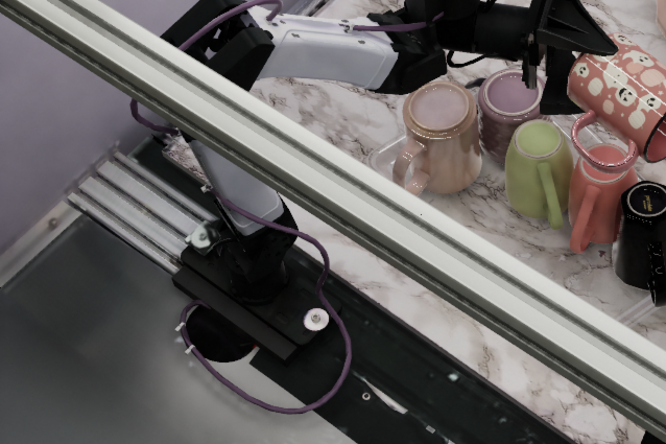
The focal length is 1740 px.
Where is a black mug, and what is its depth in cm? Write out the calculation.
Position in the image: (651, 223)
Endpoints: (639, 182), (655, 306)
Apparent size = sqrt((655 - 639)^2 + (306 - 182)^2) = 125 px
Actual size: about 13.9 cm
Depth = focal length * actual size / apparent size = 1740 * 13.9 / 125 = 193.5 cm
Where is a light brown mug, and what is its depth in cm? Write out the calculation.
Position in the image: (442, 131)
Endpoints: (406, 139), (479, 134)
Apparent size = sqrt((479 - 406)^2 + (139 - 134)^2) = 73 px
Actual size: about 8.5 cm
Depth = focal length * actual size / apparent size = 1740 * 8.5 / 73 = 202.6 cm
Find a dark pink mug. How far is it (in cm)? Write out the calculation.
Position in the image: (650, 97)
Endpoints: (584, 160), (660, 61)
Apparent size = sqrt((660 - 584)^2 + (160 - 61)^2) = 125 px
Actual size: about 12.7 cm
Depth = focal length * actual size / apparent size = 1740 * 12.7 / 125 = 176.8 cm
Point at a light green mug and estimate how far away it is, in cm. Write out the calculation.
Position in the image: (528, 177)
Endpoints: (531, 217), (546, 120)
Apparent size = sqrt((546 - 531)^2 + (217 - 120)^2) = 98 px
Actual size: about 12.1 cm
Depth = focal length * actual size / apparent size = 1740 * 12.1 / 98 = 214.8 cm
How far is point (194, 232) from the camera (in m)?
2.028
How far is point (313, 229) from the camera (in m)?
2.066
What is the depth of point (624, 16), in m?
2.228
